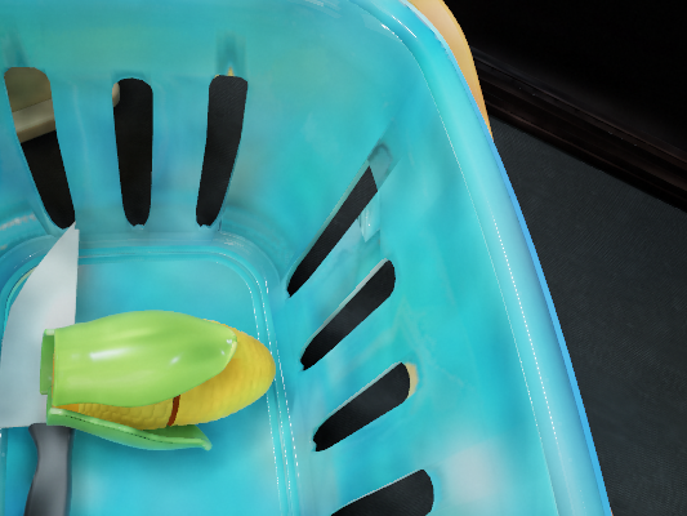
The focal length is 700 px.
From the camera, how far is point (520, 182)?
361 mm.
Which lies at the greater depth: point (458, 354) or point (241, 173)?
Point (241, 173).
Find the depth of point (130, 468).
250 mm.
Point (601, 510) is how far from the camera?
145 mm.
